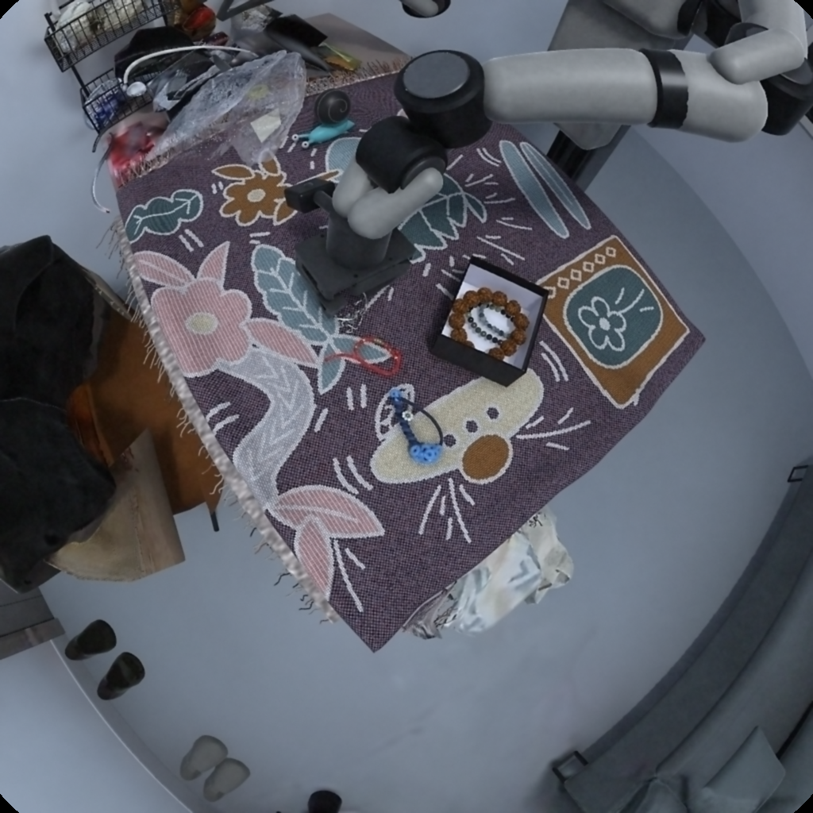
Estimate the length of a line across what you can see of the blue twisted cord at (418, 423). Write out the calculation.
Actual span ≈ 4.0 cm
Endpoints: (402, 430), (434, 418)
Apparent span = √((434 − 402)² + (430 − 418)²) = 34 px
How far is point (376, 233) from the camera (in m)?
0.287
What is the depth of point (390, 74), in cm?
57.3
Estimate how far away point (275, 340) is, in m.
0.444
